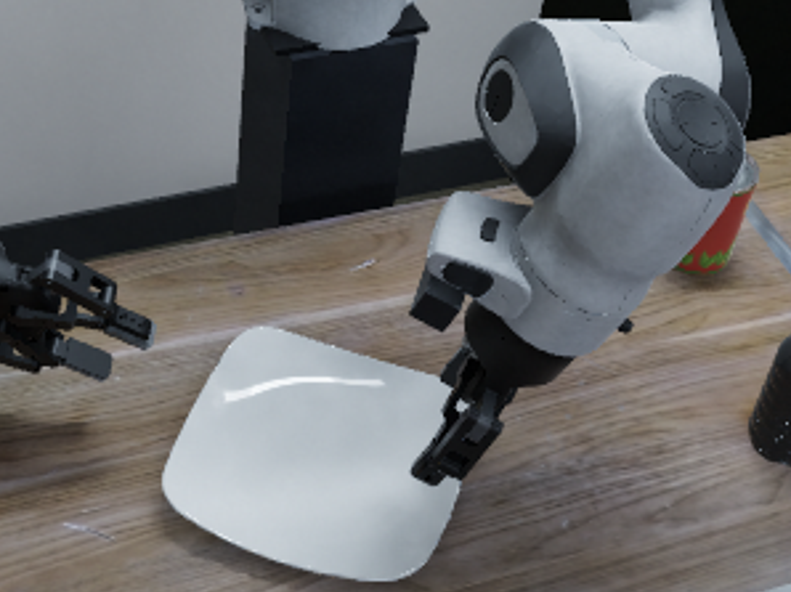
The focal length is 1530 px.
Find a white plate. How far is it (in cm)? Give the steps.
Location: (295, 407)
Edge pixels: (188, 418), (456, 498)
Span in pixels = sqrt((456 - 188)**2 + (498 - 418)**2) = 280 px
Actual span ~ 21.0 cm
Depth = focal length * actual span / span in pixels = 1530 * 21.0 / 280 = 114.8 cm
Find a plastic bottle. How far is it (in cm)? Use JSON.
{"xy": [776, 420], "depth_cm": 115.2}
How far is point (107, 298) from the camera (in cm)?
106.0
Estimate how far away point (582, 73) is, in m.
0.901
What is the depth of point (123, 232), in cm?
255.4
